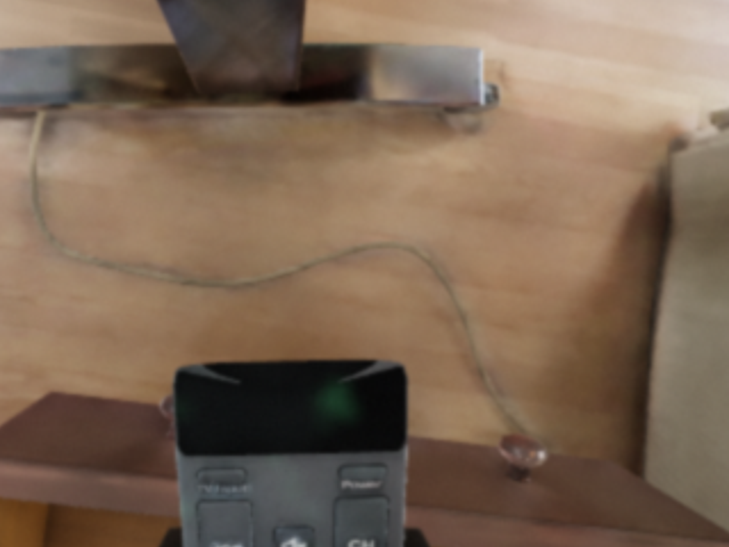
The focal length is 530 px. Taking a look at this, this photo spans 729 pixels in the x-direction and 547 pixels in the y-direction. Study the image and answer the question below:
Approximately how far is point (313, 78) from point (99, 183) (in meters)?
0.334

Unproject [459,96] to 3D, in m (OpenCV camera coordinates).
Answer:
(0.108, -0.226, 0.685)

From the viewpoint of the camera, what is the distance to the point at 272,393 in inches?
4.01

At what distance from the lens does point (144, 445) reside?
256 mm

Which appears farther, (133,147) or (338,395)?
(133,147)

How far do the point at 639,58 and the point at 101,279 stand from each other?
85.2 centimetres

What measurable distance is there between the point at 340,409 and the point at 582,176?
0.818m

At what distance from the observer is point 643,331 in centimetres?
87.0

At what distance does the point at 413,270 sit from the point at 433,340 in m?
0.108

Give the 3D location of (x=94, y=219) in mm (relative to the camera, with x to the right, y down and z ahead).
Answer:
(-388, -77, 694)

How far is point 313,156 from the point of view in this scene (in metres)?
0.753

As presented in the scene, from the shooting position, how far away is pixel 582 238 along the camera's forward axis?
84.3cm

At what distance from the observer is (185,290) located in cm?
72.6

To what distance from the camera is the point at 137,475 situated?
0.226 m

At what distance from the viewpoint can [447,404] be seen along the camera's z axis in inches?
32.05
